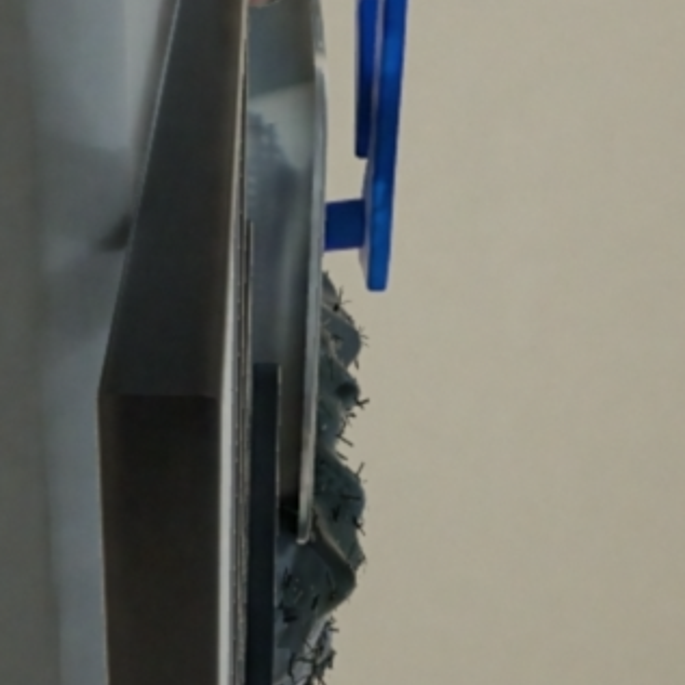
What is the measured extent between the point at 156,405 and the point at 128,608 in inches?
0.79

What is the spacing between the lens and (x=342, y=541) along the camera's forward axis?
0.735 metres

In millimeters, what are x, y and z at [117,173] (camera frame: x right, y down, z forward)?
(-22, -16, 147)

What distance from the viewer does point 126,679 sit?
130mm

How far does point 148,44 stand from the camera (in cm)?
17.3

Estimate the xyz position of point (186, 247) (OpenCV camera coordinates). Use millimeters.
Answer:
(-14, -9, 141)

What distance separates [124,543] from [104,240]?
36 millimetres

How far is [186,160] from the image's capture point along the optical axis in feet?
0.525

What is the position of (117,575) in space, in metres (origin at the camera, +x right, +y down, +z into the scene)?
(-0.019, 0.019, 0.125)

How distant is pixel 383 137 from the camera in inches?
26.06

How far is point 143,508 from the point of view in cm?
12.2

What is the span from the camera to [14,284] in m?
0.147

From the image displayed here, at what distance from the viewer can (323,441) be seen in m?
0.757

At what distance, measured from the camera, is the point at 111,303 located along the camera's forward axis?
15.1 cm

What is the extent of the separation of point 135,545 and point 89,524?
3.9cm
